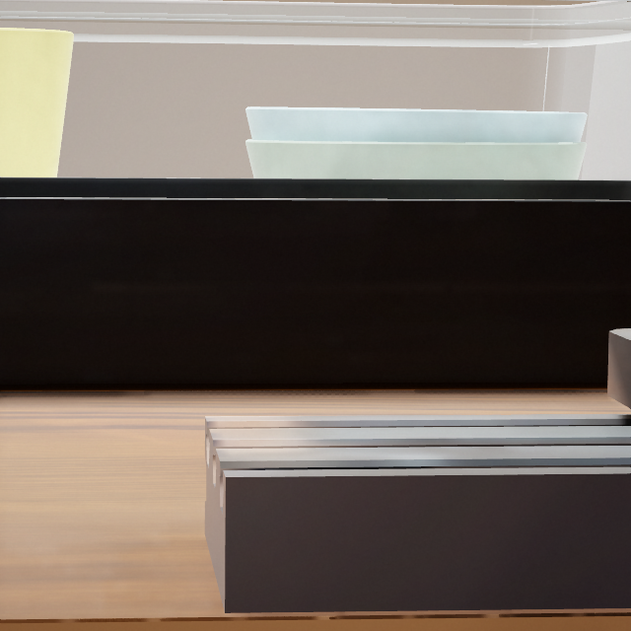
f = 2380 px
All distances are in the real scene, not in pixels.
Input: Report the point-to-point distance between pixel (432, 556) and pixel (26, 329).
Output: That's roughly 24.9 cm.
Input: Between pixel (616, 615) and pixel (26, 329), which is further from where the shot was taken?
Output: Pixel (26, 329) is the more distant one.
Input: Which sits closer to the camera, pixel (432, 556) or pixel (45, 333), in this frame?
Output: That's pixel (432, 556).
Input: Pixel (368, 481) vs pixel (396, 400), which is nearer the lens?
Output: Pixel (368, 481) is closer.
